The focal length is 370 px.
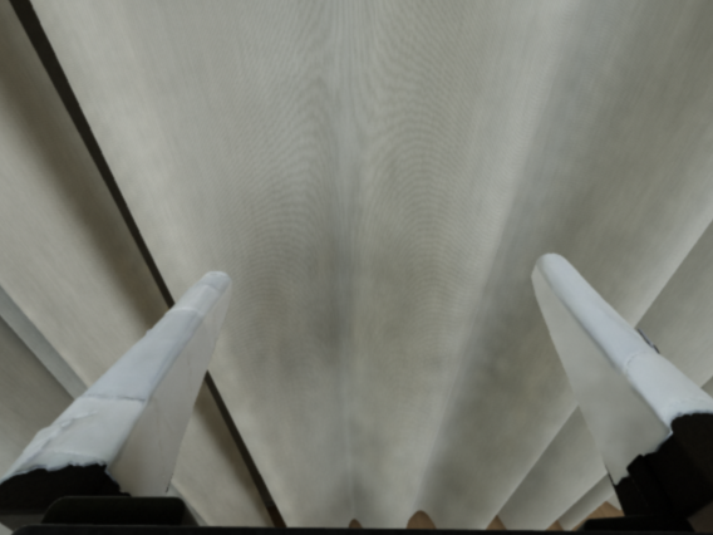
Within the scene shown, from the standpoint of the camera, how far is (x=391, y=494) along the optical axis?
2.087 feet

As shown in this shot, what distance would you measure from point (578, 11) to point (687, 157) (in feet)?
0.41

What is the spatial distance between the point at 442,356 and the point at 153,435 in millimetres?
300

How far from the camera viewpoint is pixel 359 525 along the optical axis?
3.546 ft

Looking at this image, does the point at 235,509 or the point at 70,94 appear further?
the point at 235,509

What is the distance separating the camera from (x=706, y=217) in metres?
0.26

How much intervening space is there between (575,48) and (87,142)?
0.47 m

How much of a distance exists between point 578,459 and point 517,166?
0.71 m

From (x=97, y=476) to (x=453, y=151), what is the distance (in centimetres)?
22.6

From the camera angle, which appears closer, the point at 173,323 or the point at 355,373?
the point at 173,323

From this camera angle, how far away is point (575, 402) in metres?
0.43

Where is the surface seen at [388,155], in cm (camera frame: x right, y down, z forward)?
(2.5, -8.6, 28.2)

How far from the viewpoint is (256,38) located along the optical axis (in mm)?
213

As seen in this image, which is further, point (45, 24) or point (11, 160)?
point (11, 160)

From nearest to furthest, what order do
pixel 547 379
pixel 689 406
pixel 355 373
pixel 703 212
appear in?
pixel 689 406 → pixel 703 212 → pixel 547 379 → pixel 355 373

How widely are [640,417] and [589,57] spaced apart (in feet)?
1.03

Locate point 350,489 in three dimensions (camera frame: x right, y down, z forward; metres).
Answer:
(-0.013, 0.535, 0.891)

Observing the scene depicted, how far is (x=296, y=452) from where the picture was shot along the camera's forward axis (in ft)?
1.69

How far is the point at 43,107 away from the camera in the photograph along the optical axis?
0.23 m

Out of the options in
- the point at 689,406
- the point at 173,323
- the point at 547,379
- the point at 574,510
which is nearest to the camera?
the point at 689,406

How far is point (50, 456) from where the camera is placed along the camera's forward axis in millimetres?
62

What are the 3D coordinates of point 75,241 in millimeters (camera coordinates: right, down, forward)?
(-183, -17, 245)

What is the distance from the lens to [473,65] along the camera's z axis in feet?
0.65
